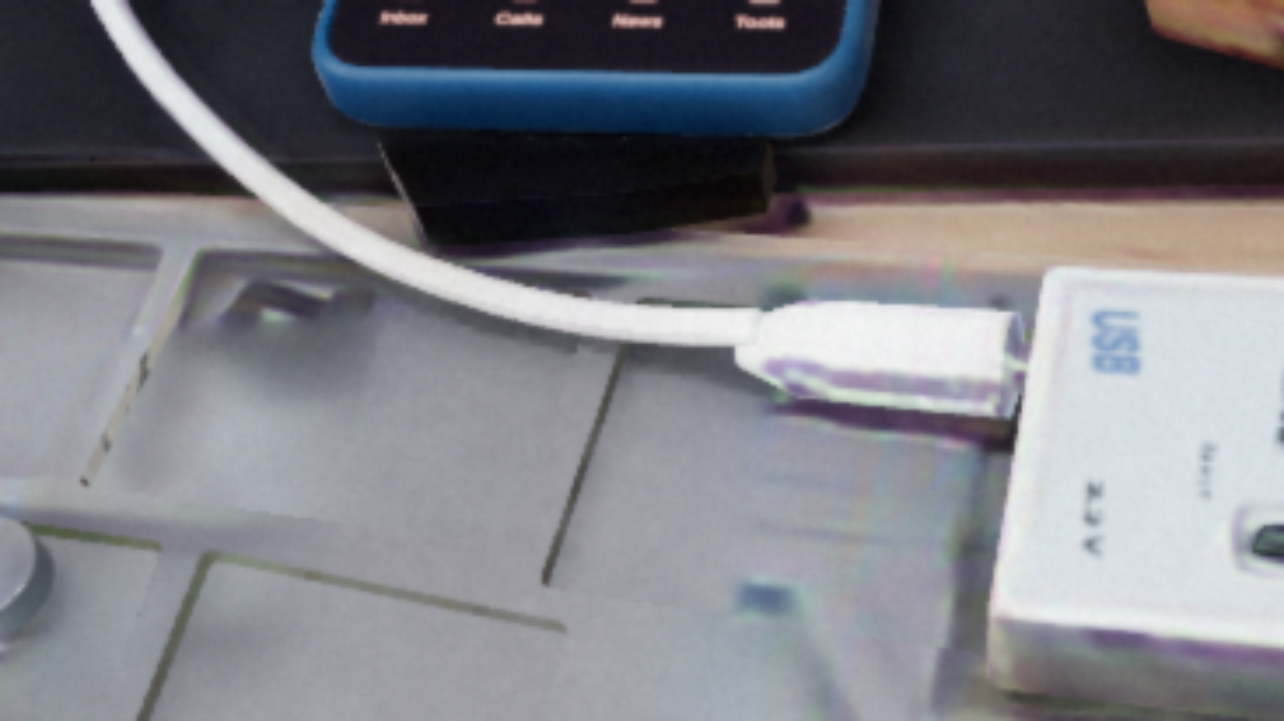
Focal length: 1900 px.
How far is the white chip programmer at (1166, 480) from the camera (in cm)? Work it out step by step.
Real size ~ 5.2 cm
Edges: (1155, 706), (1177, 273)
Apparent size = sqrt((1177 - 1155)**2 + (706 - 273)**2) = 434 px
Depth = focal length * real size / apparent size = 1900 * 5.2 / 434 = 22.8 cm
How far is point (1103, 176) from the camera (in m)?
0.257
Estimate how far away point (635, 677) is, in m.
0.228
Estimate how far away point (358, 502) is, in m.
0.250
